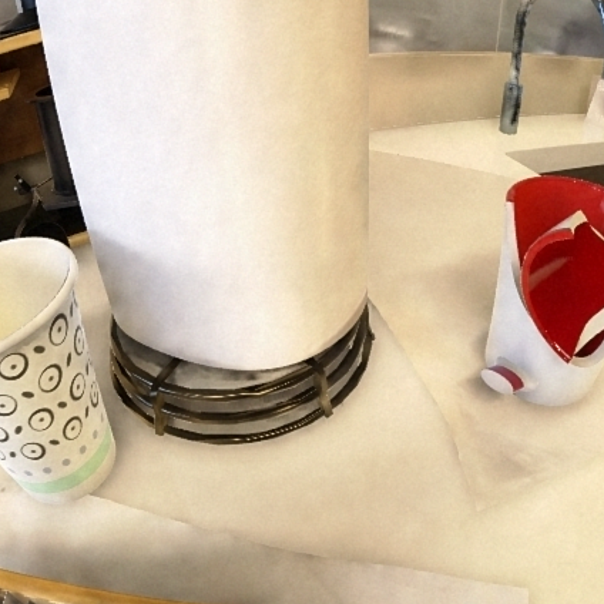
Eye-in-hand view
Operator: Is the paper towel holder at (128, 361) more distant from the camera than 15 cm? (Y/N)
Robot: Y.
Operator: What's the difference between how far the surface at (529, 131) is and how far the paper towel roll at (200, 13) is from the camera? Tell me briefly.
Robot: Looks like 49.8 cm.
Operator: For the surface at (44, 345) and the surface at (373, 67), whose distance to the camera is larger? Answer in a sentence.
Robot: The surface at (373, 67) is deeper.
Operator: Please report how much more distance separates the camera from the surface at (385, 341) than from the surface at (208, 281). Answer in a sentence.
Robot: That's about 10.6 cm.
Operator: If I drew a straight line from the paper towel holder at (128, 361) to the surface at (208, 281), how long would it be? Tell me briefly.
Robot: Close to 8.7 cm.
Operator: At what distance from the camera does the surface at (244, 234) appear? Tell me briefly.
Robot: Depth: 20.7 cm.
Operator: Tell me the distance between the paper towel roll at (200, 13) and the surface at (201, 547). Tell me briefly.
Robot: Somewhere around 21.7 cm.
